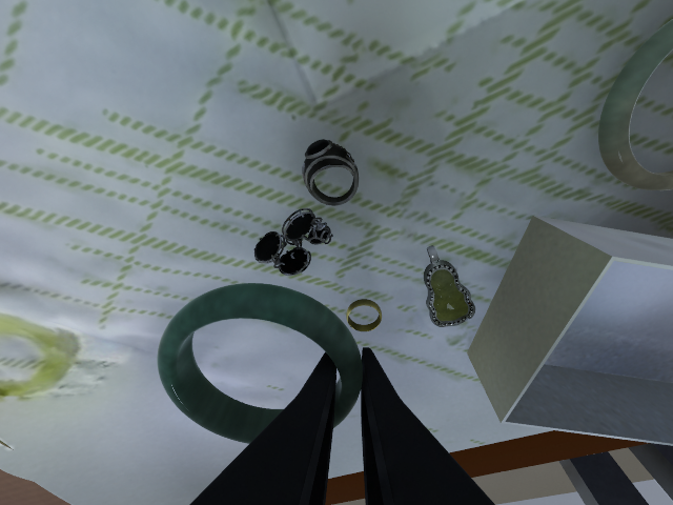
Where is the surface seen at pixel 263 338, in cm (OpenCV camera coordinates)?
(-4.7, 5.7, 18.1)

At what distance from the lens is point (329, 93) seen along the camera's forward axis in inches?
4.65

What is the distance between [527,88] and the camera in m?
0.110

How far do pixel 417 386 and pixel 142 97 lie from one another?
0.229 metres

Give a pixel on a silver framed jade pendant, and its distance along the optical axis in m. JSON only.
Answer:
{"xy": [445, 298], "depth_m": 0.152}

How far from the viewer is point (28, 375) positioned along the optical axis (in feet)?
0.606

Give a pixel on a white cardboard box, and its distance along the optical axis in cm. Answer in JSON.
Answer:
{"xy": [575, 328], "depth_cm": 15.9}

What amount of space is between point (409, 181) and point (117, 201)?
148 mm

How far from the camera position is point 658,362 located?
0.166m

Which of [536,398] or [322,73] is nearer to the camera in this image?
[322,73]

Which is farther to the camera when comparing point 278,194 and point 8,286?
point 8,286

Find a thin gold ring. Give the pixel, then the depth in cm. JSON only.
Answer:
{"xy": [362, 328], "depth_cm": 16.8}

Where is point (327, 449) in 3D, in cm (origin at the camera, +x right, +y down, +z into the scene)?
(-0.2, 6.0, 8.3)

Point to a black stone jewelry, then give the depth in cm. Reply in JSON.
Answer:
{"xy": [265, 245], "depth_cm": 14.2}

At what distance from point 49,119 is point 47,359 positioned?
0.154 meters

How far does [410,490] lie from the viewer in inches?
1.70

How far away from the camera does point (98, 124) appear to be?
0.127m

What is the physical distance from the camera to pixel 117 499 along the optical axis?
0.739 ft

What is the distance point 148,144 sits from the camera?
129 mm

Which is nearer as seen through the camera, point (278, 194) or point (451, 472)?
point (451, 472)

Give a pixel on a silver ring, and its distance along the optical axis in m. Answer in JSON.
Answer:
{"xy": [317, 161], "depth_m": 0.114}

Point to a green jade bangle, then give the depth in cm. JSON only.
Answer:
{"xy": [178, 366], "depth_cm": 9.8}

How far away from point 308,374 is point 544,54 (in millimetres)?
214
